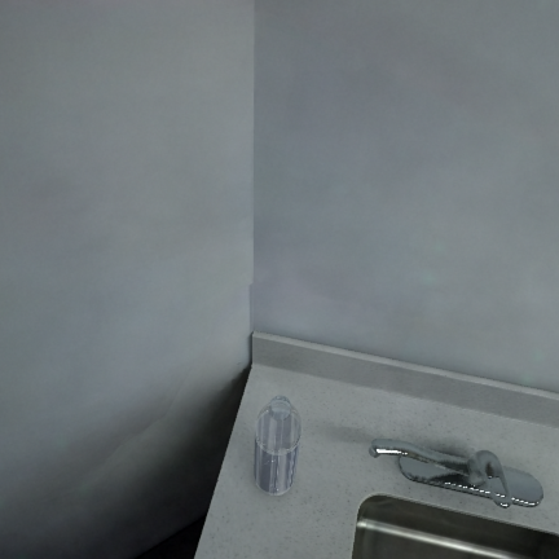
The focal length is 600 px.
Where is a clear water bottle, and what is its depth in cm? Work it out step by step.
Pixel: (278, 440)
Edges: (255, 448), (298, 449)
Apparent span = √((298 - 255)² + (449 - 448)²) = 43 px
Physical span ≈ 6.7 cm
Depth = focal length × physical span / apparent span = 600 × 6.7 / 43 = 93.5 cm
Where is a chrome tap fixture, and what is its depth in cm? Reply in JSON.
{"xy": [491, 467], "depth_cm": 99.5}
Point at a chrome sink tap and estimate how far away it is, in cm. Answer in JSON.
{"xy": [386, 445], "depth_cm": 96.3}
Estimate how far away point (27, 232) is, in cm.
69.2
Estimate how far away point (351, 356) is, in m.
1.120
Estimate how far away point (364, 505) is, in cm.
114.9
